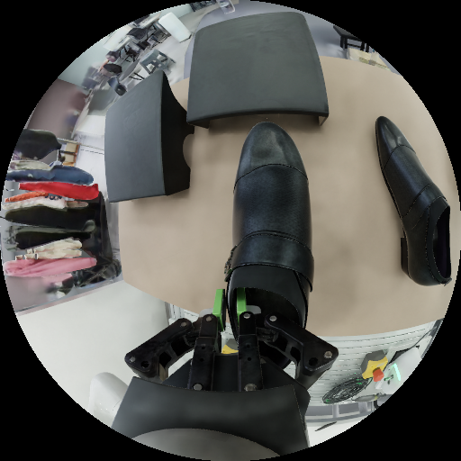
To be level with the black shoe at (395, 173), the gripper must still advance 18 mm.
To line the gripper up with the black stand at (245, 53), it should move 22 mm right and 333 mm up.
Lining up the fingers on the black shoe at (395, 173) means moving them 235 mm right and 148 mm up.
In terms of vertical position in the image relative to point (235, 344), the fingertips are further up.
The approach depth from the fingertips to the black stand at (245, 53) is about 69 mm.
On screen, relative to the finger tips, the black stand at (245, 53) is higher.
